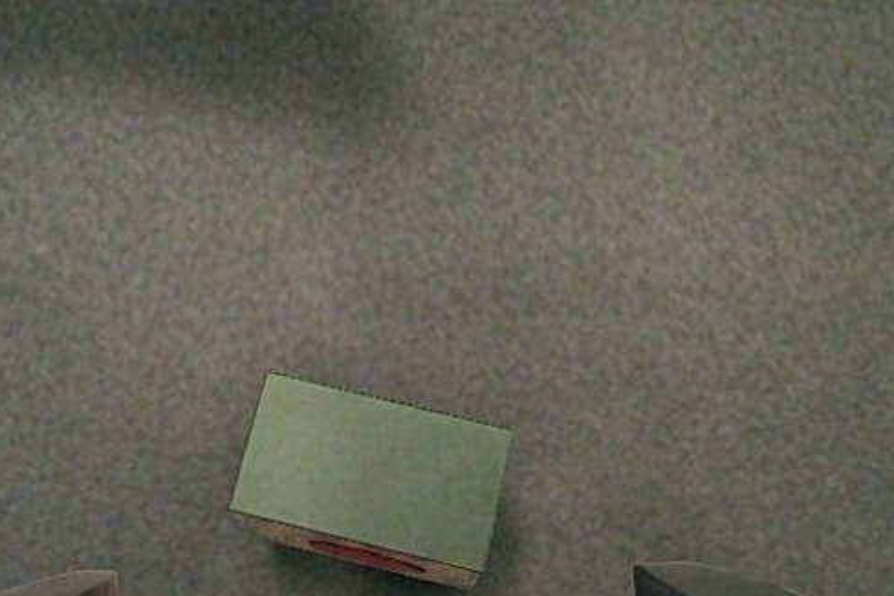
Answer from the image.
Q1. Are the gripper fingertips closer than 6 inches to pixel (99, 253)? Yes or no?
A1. yes

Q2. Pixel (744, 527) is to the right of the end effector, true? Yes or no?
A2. yes

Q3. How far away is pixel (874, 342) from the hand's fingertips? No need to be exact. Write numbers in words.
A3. four inches

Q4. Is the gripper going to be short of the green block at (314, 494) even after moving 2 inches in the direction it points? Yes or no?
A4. no

